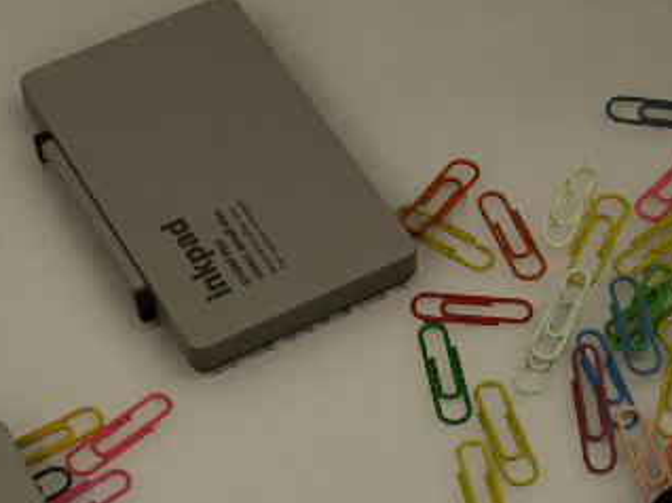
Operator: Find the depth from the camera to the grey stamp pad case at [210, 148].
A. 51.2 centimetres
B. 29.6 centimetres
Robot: A
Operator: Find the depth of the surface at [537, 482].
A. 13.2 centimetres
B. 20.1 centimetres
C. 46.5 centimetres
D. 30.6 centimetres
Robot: C
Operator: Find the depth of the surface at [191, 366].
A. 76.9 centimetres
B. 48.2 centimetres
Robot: B
